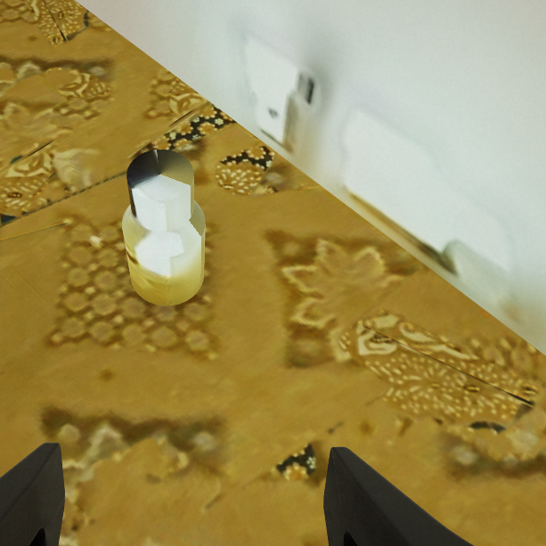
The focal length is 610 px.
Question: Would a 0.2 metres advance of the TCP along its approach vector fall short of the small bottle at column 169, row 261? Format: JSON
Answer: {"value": false}

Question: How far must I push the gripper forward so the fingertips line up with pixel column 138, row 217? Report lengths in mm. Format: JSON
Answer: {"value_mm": 125}

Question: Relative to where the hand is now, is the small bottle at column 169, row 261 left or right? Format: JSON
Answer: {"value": "left"}

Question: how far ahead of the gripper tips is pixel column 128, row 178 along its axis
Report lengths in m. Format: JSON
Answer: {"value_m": 0.123}

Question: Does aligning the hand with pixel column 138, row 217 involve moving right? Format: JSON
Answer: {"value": false}

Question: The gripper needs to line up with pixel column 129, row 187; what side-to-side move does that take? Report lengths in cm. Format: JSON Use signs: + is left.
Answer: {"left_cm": 2.3}

